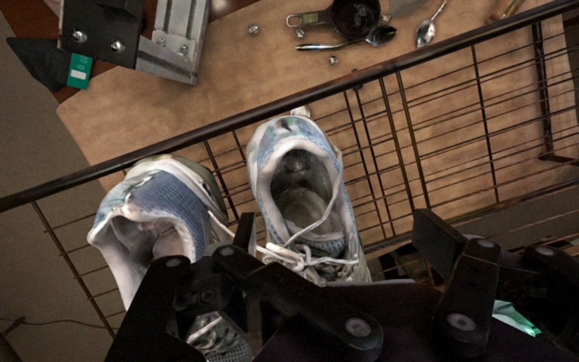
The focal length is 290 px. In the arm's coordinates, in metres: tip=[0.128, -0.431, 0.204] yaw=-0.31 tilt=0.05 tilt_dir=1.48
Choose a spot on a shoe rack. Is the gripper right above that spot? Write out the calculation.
Shoe rack: pixel (12, 201)
Going straight down, the gripper lands at: (310, 174)
Offset right in the image ≈ -0.298 m
Offset up in the image ≈ -0.027 m
Image right, in the arm's axes = (cos(yaw), sin(yaw)) = (cos(-0.31), sin(-0.31)) = (0.952, -0.305)
Image up, in the arm's axes = (-sin(yaw), cos(yaw)) = (0.305, 0.952)
Move = offset right × image right + offset up × image up = -0.298 × (0.952, -0.305) + (-0.027) × (0.305, 0.952) = (-0.292, 0.065) m
Goal = tip + move = (0.128, -0.431) + (-0.292, 0.065) = (-0.164, -0.366) m
Distance to move = √((-0.292)² + 0.065²) = 0.299 m
Lined up (within 0.02 m)? 0.299 ≥ 0.02, so no
